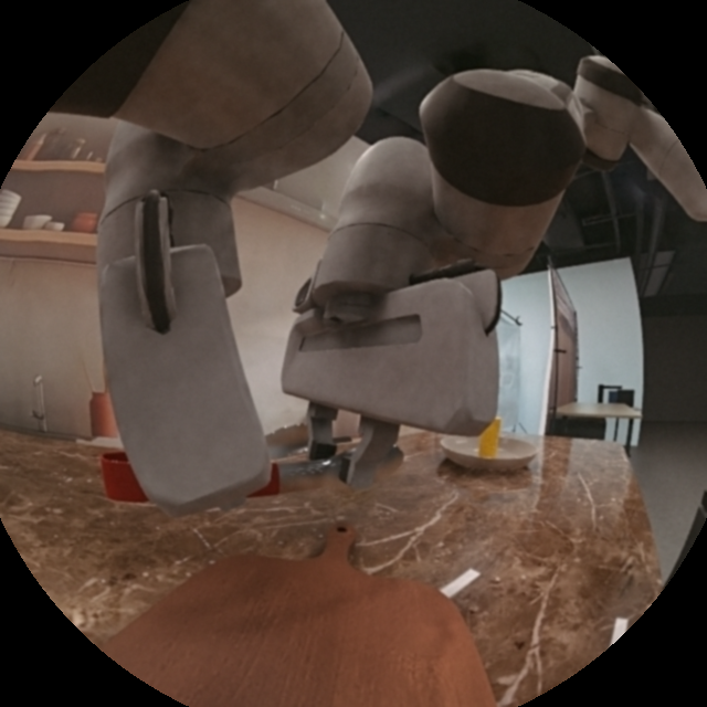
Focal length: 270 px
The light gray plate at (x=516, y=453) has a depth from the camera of 56.9 centimetres.
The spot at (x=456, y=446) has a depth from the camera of 65.0 centimetres.
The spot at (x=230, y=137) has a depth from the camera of 7.6 centimetres.
